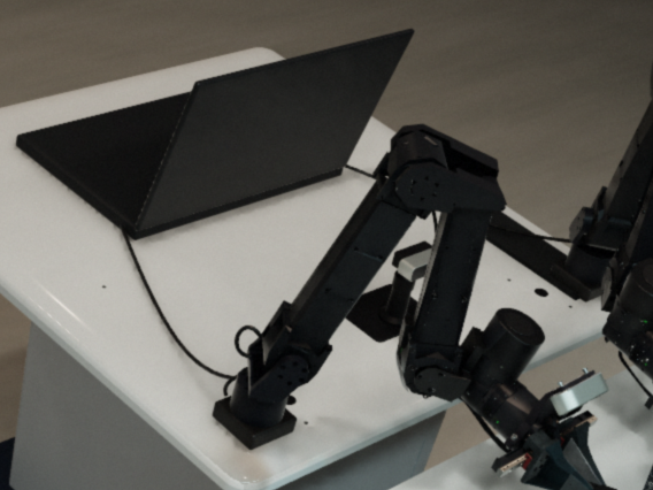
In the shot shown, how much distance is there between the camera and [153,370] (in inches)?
79.20

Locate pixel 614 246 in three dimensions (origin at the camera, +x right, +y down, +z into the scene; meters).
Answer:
(0.374, 0.002, 2.279)

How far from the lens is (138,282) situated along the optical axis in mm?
2157

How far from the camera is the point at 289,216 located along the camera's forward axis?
2.361m

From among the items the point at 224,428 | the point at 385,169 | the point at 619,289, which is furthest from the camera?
the point at 619,289

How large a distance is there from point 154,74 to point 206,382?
755mm

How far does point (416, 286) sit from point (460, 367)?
370 millimetres

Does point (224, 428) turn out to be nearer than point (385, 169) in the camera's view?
No

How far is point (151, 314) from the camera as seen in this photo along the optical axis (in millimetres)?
2105

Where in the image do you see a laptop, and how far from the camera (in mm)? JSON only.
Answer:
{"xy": [292, 140], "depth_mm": 2312}

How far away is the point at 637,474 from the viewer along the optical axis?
6.693 ft

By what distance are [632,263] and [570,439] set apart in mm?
293

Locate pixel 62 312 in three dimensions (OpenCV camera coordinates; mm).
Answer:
(-313, 80, 2077)

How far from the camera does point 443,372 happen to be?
189.7cm

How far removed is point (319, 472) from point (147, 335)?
332 millimetres

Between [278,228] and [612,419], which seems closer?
[612,419]

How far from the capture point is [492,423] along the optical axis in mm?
1923

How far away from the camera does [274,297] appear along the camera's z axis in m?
2.190
